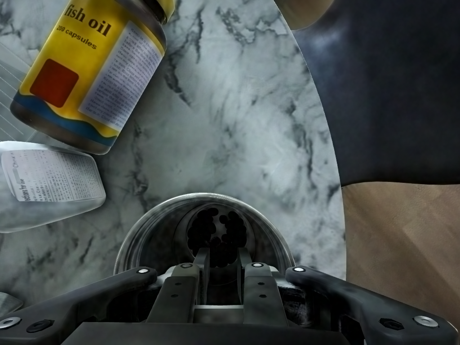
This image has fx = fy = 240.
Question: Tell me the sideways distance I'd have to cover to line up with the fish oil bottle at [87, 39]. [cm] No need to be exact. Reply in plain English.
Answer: Should be 10 centimetres to the left.

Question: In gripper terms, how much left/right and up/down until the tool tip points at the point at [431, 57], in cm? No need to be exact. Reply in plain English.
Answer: Shift 30 centimetres to the right and 24 centimetres up.

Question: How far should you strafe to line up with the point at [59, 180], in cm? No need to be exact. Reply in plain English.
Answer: 12 centimetres to the left or so.

